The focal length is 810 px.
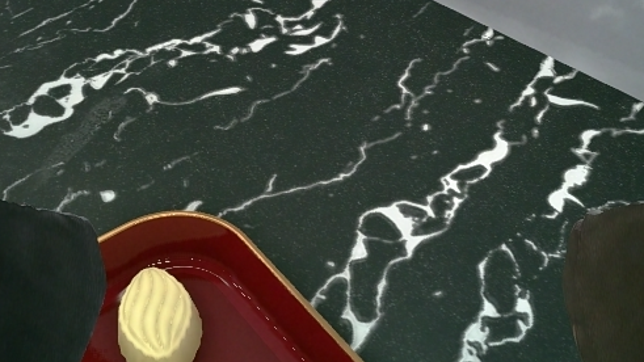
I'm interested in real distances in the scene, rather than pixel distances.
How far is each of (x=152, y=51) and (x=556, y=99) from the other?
18.6cm

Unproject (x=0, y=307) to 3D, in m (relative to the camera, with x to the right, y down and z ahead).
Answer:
(-0.030, 0.012, 0.077)

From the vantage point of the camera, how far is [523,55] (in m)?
0.379

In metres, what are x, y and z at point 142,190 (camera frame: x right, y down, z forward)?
(-0.070, 0.004, 0.319)

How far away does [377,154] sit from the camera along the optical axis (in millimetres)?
334

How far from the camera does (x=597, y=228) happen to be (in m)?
0.089

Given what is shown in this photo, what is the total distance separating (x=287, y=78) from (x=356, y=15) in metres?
0.059

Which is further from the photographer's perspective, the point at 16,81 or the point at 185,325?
the point at 16,81

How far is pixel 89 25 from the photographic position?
39.3cm

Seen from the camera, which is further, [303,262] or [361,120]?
[361,120]

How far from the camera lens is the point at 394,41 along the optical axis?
386mm

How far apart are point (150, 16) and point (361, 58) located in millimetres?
107

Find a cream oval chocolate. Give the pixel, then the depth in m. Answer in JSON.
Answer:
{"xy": [151, 349], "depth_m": 0.252}

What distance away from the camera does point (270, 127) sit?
0.344 meters

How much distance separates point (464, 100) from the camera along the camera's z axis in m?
0.357

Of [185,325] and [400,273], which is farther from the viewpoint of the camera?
[400,273]

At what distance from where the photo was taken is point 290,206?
31.4cm

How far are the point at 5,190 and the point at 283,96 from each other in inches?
4.69
